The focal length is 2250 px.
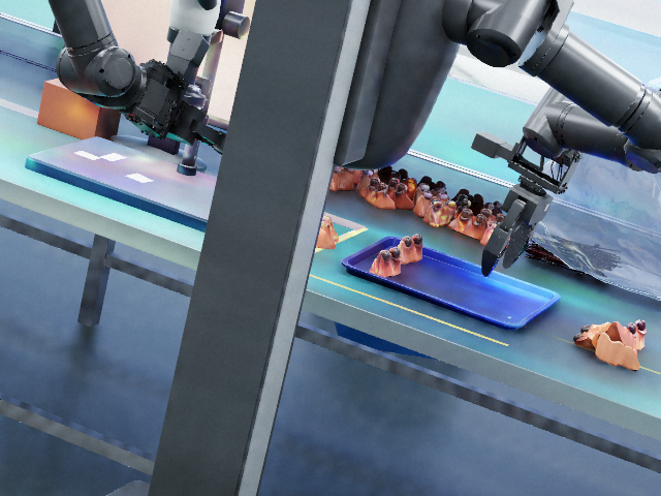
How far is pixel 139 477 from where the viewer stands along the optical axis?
4668mm

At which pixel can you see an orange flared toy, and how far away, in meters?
[411,255], 3.881 meters

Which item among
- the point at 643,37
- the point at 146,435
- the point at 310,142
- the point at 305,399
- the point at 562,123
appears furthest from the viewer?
the point at 305,399

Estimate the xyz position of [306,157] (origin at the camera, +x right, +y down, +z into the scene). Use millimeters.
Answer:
(-35, -131, 3252)

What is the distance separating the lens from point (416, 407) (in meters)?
5.42

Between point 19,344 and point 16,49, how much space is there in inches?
32.20

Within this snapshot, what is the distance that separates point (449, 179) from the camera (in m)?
4.50

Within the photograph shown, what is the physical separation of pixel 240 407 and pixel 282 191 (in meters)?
0.34

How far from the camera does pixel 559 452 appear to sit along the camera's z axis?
5348 mm

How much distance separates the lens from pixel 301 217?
3280 mm

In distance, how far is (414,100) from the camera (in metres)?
3.37

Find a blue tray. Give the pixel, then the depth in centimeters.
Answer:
[435,272], 386.3 centimeters

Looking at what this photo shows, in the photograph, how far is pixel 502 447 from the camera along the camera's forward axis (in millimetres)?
5291

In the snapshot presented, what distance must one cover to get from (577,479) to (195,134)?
1957 millimetres

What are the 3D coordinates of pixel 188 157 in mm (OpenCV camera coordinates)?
(-254, -161, 4018)

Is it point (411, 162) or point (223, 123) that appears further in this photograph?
point (411, 162)

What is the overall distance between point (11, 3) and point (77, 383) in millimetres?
878

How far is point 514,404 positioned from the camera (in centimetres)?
502.7
